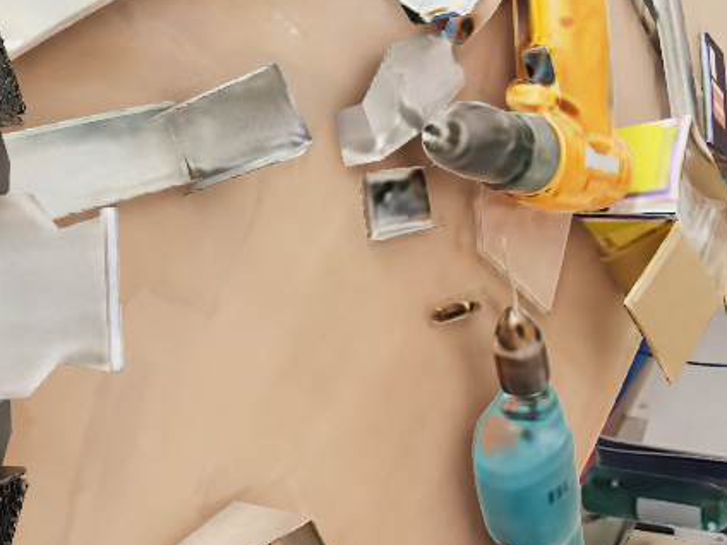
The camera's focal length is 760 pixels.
1. depth check: the small metal scrap at <28, 281> vs the bent metal channel offcut at <223, 146>, which is farther
the bent metal channel offcut
2. I'm trying to figure out if pixel <688, 256> or pixel <427, 475> is closer to the camera. Which?
pixel <427, 475>
3. Could you work out the distance between the bent metal channel offcut at <223, 146> and the small metal scrap at <28, 281>?
13.6 cm
4. What's farther from the viewpoint: pixel <270, 218> or pixel <69, 5>?
pixel <270, 218>
5. Pixel <120, 259> is how far from the camera?
29.1 cm
6. From pixel <270, 218>, how far is pixel <204, 9>?
10.1 cm
7. In this picture, how far from the camera is pixel <357, 124>?
36.8 cm
